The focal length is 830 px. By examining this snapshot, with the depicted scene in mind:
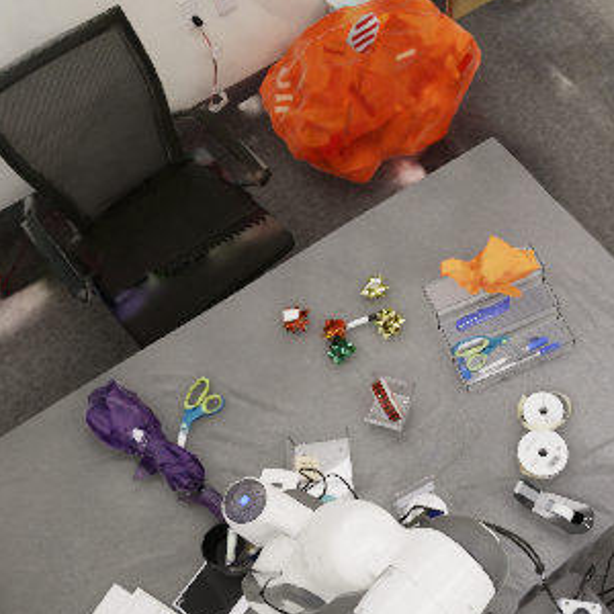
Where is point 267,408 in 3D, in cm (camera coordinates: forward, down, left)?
(179.4, 21.8, 8.1)

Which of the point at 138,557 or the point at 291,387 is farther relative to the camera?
the point at 291,387

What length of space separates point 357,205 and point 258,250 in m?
0.693

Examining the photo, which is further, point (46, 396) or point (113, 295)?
point (46, 396)

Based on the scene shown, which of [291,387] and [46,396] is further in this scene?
[46,396]

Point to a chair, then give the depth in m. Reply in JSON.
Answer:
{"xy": [97, 158], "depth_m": 2.374}

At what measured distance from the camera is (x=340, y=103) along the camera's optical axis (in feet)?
8.885

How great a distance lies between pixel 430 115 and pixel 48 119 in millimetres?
1163

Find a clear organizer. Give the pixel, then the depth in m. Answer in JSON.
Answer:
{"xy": [451, 295], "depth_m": 1.755}

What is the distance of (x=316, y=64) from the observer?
110.90 inches

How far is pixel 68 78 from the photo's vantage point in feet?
7.255

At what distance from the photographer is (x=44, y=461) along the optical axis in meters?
1.832

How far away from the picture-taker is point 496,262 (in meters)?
1.717

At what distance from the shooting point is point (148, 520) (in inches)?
67.76

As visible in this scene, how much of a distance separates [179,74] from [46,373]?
1099 millimetres

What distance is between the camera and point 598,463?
1592 millimetres

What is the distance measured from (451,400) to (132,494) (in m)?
0.685

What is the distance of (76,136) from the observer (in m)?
2.294

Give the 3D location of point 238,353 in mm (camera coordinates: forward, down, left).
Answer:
(1873, 104, 145)

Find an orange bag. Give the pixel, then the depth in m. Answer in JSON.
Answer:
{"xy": [371, 56], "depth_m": 2.780}
